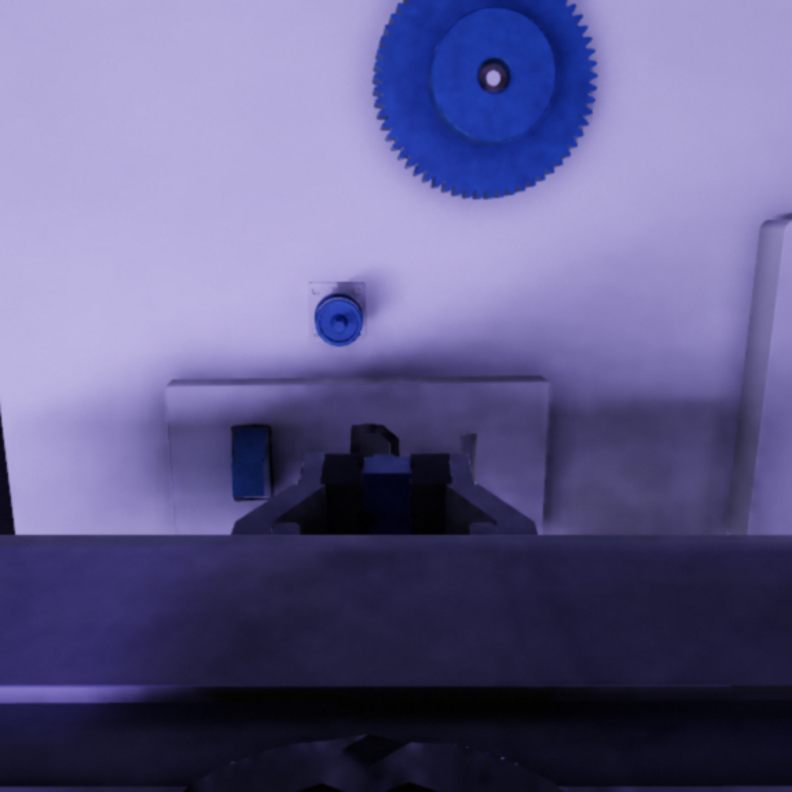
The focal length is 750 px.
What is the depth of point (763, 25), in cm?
21.8
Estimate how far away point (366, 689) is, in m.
0.11
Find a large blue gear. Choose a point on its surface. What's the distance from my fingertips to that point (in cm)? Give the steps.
Where the fingertips would meet: at (387, 474), depth ≈ 19.2 cm
Large blue gear: at (437, 33), depth ≈ 20.2 cm
Ahead = object depth - fingertip depth = 20.2 - 19.2 = 1.0 cm
Right of the fingertips ≈ 1.3 cm
Down from the fingertips ≈ -11.8 cm
Distance = sqrt(ahead^2 + right^2 + down^2) = sqrt(1.0^2 + 1.3^2 + (-11.8)^2) = 11.9 cm
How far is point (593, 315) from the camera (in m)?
0.23
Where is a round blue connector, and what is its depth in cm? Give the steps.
Position in the image: (343, 326)
Edges: (315, 319), (362, 319)
Apparent size = 362 - 315 = 47 px
Real size ≈ 1.3 cm
Depth = focal length * real size / apparent size = 750 * 1.3 / 47 = 20.7 cm
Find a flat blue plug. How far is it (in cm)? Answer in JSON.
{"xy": [245, 461], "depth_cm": 21.1}
